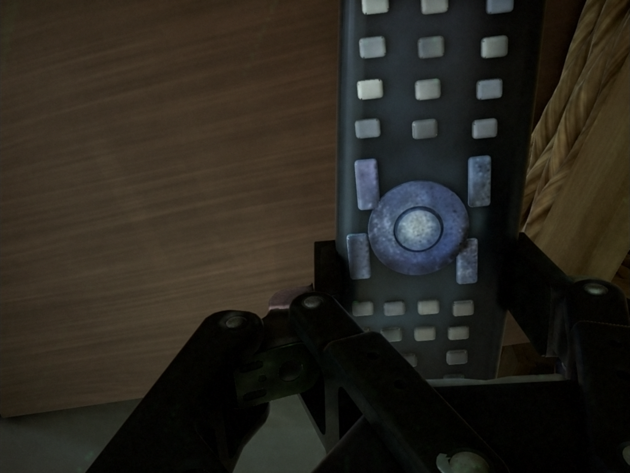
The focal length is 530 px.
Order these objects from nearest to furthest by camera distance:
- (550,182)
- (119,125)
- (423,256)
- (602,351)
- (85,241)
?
(602,351)
(423,256)
(550,182)
(119,125)
(85,241)

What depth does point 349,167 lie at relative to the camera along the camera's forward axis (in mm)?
143

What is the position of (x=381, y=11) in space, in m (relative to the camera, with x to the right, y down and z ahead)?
(0.016, -0.054, 0.126)

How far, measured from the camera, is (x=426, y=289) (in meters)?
0.157

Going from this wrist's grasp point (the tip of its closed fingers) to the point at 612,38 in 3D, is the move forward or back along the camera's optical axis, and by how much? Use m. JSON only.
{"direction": "forward", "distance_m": 0.051}

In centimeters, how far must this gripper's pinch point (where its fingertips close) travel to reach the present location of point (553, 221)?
8.4

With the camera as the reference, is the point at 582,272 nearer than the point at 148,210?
Yes

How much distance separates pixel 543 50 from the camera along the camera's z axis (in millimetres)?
276

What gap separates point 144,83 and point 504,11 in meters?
0.229

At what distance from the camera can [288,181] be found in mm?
317

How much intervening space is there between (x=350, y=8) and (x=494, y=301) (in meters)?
0.092

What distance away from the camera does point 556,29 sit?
0.271m

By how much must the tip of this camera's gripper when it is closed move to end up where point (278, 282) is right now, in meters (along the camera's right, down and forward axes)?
(-0.057, 0.022, 0.170)

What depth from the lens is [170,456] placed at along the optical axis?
8.3cm

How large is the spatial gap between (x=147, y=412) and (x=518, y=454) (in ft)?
0.204

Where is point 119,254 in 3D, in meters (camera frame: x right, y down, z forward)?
(-0.128, 0.012, 0.348)

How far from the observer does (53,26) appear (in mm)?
295

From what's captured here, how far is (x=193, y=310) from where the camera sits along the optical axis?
1.177 ft

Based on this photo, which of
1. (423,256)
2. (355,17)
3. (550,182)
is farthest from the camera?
(550,182)

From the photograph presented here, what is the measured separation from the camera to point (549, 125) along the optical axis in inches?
10.30

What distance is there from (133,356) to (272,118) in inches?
7.89

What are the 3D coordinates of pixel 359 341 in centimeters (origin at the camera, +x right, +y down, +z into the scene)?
(0.9, 2.0, 10.2)

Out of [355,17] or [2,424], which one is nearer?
[355,17]

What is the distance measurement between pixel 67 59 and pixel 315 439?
0.414m

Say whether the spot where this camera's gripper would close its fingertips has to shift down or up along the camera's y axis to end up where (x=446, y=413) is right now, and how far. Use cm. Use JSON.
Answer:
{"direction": "down", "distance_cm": 2.0}

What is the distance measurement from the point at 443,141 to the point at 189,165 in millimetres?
210

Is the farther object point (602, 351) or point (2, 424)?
point (2, 424)
